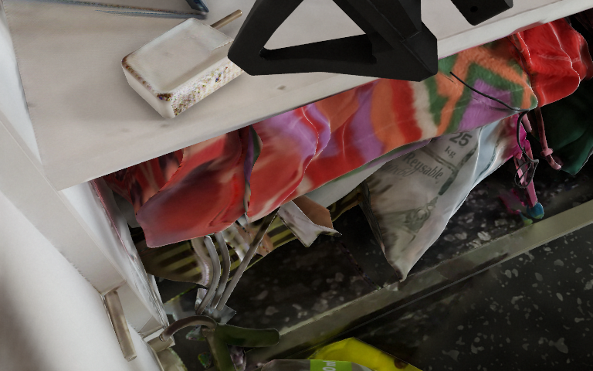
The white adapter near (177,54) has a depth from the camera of 310 millimetres.
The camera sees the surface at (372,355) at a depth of 612 millimetres.
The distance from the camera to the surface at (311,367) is 561 millimetres.
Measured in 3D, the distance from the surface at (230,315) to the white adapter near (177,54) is 357 millimetres.
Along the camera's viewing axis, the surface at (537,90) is 570 millimetres out.
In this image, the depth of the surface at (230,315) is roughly 593 millimetres.
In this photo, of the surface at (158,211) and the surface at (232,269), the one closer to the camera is the surface at (158,211).
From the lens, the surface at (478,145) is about 603 millimetres away.
